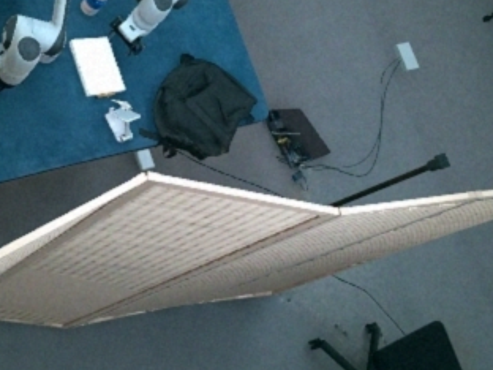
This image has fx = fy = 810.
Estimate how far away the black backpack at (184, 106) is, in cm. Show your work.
Real size ≈ 34.2 cm
Edge pixels: (159, 88), (232, 140)
Size in the image = √((232 − 159)² + (140 − 88)²) = 90 px
Depth = focal length × real size ÷ size in the image = 810 × 34.2 ÷ 90 = 307.8 cm
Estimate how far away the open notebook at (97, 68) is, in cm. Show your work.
Real size ≈ 21.0 cm
Edge pixels: (88, 38), (106, 93)
Size in the image = √((106 − 88)² + (93 − 38)²) = 58 px
Depth = focal length × real size ÷ size in the image = 810 × 21.0 ÷ 58 = 293.3 cm
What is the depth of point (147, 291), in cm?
266.1
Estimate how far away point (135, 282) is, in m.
2.568
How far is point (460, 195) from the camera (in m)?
2.145
